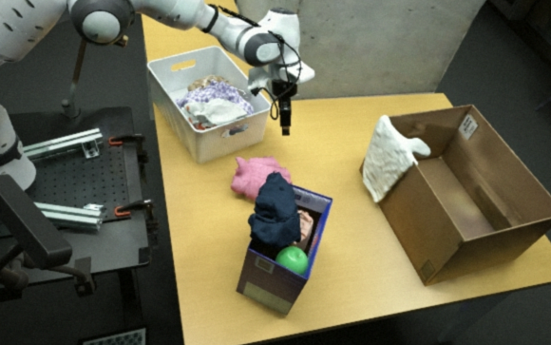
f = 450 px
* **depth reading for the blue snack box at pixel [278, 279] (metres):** 1.11
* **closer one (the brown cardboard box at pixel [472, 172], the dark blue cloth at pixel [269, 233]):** dark blue cloth
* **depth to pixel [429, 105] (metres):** 1.94
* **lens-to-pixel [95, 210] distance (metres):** 1.19
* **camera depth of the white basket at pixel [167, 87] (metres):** 1.69
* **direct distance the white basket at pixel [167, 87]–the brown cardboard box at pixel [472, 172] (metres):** 1.15
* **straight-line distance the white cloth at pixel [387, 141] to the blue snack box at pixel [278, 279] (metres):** 0.56
